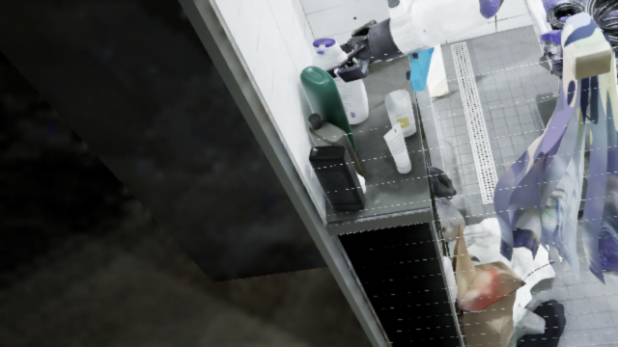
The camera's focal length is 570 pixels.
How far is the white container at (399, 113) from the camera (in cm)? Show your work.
Actual size ≈ 5.0 cm
Opposite edges: (389, 116), (413, 110)
Size in the image = √((413 − 389)² + (116 − 110)²) = 25 px
Depth = focal length × actual size / size in the image = 570 × 5.0 / 25 = 114.0 cm
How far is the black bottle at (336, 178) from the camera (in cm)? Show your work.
Actual size ≈ 7.3 cm
Opposite edges: (320, 185), (355, 171)
Size in the image = √((355 − 320)² + (185 − 171)²) = 38 px
Depth = focal length × actual size / size in the image = 570 × 7.3 / 38 = 109.5 cm
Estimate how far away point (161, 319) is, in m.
2.33
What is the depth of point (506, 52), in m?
2.58
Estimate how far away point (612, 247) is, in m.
1.36
